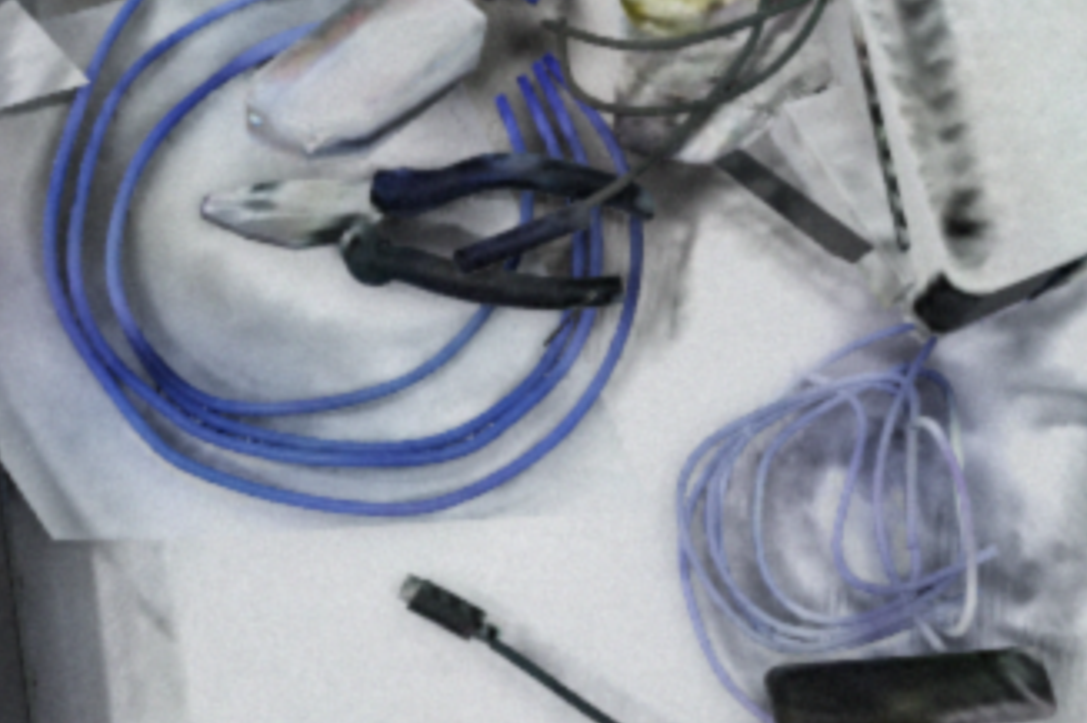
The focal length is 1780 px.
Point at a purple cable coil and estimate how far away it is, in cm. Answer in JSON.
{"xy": [898, 611], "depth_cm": 61.9}
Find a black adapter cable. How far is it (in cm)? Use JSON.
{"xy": [845, 688], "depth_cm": 59.8}
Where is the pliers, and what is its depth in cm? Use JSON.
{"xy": [415, 191], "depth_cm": 65.8}
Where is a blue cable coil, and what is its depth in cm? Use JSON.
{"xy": [325, 454], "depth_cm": 62.3}
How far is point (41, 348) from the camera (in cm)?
62.7
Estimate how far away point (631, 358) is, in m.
0.660
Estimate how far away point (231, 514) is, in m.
0.621
